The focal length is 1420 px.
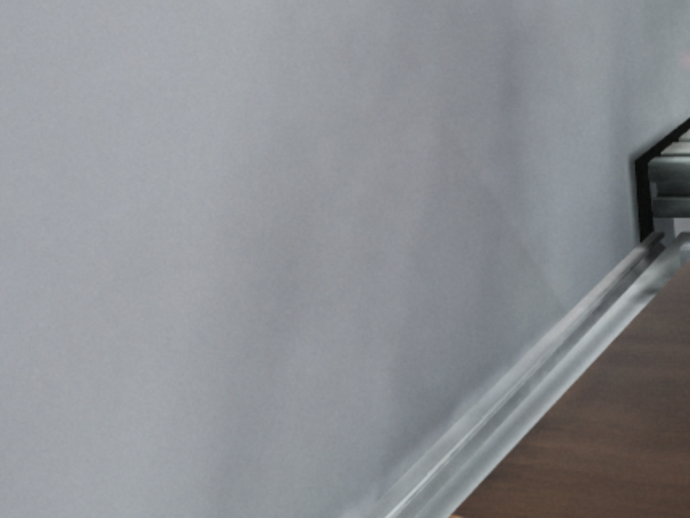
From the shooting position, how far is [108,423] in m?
0.375

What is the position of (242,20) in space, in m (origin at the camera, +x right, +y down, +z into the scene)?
(-0.030, -0.071, 0.423)

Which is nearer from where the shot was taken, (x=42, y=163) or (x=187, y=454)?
(x=42, y=163)

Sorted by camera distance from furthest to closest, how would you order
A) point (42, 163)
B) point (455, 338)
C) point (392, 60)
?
point (455, 338) → point (392, 60) → point (42, 163)

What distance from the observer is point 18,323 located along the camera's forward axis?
34.7 centimetres

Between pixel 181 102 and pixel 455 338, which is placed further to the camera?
pixel 455 338

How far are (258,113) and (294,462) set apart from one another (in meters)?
0.111

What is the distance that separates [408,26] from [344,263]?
94mm

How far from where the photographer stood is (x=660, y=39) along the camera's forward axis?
73.3 cm

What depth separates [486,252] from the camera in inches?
22.22

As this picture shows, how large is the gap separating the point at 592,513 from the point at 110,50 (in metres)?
0.179

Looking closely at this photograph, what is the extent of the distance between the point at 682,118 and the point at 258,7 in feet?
1.300

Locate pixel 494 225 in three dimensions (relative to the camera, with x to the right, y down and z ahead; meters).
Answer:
(0.060, -0.014, 0.570)

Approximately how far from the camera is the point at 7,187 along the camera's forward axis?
344 millimetres

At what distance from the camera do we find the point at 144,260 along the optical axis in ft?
1.269

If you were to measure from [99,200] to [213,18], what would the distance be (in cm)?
7.2

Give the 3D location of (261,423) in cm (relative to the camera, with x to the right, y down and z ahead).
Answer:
(-2.5, 5.0, 43.5)

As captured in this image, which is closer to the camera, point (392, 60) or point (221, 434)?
point (221, 434)

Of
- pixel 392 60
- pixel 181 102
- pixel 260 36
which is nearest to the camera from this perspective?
pixel 181 102

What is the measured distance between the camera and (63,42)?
14.15 inches

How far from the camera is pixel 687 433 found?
0.420 m

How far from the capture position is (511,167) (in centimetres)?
58.3
